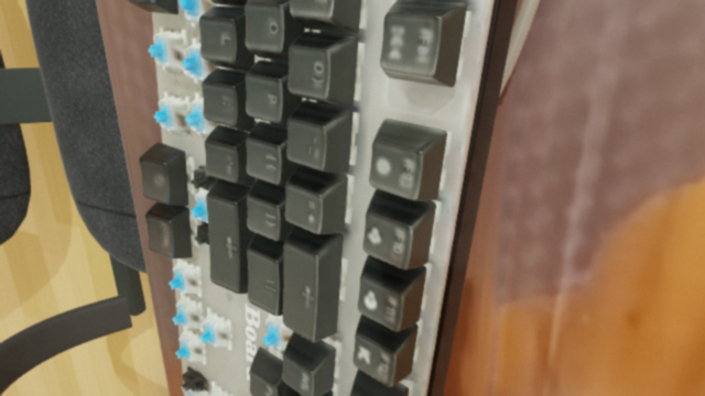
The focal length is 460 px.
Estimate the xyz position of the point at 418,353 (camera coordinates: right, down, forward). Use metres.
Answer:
(0.021, 0.049, 0.143)

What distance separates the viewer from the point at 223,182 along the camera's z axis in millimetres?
165

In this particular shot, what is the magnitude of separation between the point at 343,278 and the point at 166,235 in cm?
8.0

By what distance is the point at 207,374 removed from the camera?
22.5cm

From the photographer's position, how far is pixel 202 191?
0.595 ft

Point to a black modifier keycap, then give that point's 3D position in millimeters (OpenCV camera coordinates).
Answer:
(159, 219), at (-78, 9, 184)

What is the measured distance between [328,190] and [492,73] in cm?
5.3

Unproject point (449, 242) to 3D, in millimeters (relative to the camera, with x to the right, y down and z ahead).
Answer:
(27, 12, 126)

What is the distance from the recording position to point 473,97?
4.41 inches

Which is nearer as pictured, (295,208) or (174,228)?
(295,208)

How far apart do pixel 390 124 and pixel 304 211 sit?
37 mm

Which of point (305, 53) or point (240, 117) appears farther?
point (240, 117)

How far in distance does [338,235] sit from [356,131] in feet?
0.11

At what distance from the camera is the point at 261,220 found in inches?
5.87

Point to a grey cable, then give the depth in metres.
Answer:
[524, 21], 0.118 metres

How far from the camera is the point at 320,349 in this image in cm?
15.7

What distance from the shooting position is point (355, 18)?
0.12 meters

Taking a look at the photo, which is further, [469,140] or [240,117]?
[240,117]

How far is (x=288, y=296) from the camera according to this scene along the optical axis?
0.15 m
